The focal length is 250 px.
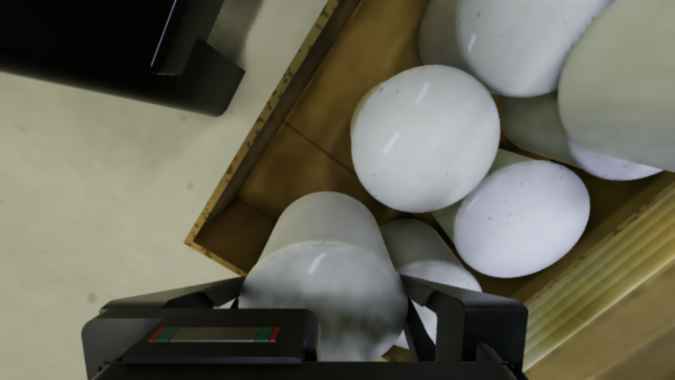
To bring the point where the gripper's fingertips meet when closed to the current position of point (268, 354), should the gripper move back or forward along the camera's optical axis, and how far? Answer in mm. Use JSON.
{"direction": "back", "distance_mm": 96}

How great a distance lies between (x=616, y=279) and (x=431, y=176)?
204 mm

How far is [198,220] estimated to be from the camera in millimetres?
173

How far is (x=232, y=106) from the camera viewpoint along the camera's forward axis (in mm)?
231

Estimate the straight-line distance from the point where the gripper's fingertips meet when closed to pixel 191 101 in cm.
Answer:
16.0

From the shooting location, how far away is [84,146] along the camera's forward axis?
24.3cm

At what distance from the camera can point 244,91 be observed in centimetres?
22.6

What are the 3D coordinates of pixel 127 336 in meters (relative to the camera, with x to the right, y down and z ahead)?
(-0.063, 0.044, 0.076)

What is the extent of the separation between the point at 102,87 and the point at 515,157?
250 mm

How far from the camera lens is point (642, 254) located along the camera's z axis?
0.679 ft

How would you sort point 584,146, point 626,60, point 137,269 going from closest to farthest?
point 626,60 → point 584,146 → point 137,269

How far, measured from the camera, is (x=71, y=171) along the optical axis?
253 mm

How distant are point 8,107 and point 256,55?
0.235 m

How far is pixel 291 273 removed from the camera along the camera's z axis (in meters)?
0.123

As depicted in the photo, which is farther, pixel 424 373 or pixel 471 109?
pixel 471 109

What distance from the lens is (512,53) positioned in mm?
135

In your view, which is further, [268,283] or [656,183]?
[656,183]

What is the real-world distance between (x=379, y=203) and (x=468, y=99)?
0.451 feet

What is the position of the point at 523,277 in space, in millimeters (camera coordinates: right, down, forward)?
(151, 71, 204)

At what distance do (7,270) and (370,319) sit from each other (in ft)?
1.435

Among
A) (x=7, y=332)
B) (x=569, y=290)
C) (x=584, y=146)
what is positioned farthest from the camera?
(x=7, y=332)

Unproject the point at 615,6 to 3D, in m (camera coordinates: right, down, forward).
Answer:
(0.132, -0.087, 0.119)

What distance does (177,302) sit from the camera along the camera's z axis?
0.292 feet

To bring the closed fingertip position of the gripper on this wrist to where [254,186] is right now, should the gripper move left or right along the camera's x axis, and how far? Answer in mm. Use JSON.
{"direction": "left", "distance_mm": 76}

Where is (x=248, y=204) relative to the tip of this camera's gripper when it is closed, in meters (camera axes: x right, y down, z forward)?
(-0.084, -0.046, 0.101)

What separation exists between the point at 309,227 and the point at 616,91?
0.153 meters

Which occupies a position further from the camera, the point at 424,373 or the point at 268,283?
the point at 268,283
